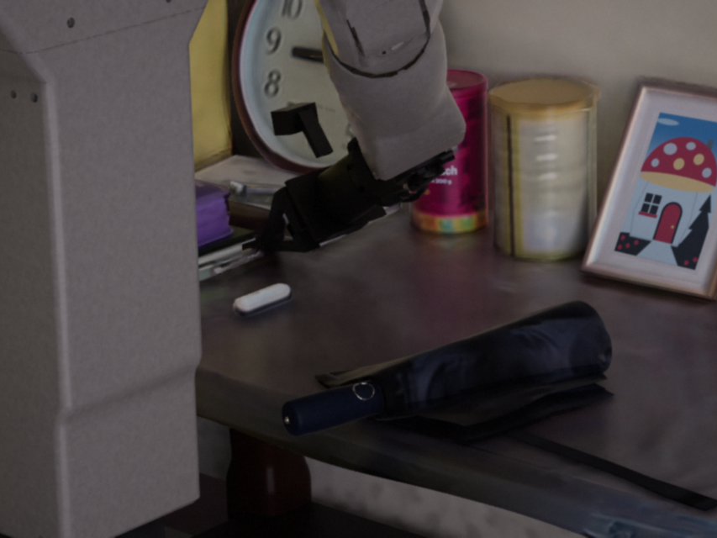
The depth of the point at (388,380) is 2.48 m.
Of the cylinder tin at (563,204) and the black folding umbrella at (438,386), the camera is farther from the cylinder tin.
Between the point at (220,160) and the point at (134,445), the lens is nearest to the point at (134,445).
